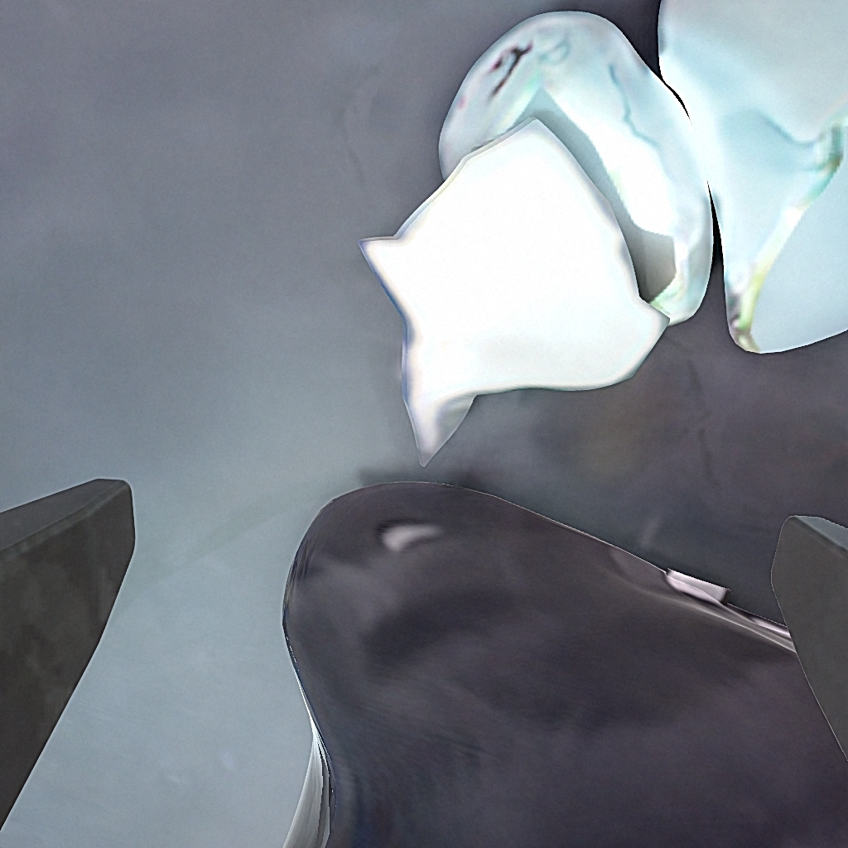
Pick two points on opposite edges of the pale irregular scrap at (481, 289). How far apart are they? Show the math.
Physical size ≈ 5.5 cm
Edge pixels: (402, 324), (621, 229)
Size in pixels = √((621 − 402)² + (324 − 229)²) = 239 px
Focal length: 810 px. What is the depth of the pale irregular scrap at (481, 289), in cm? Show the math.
Depth = focal length × physical size / size in pixels = 810 × 5.5 / 239 = 18.6 cm
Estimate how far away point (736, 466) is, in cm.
21.2
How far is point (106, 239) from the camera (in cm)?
24.2
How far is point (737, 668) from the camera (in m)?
0.178
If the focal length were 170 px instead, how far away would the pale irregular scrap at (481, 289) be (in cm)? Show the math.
Depth = focal length × physical size / size in pixels = 170 × 5.5 / 239 = 3.9 cm
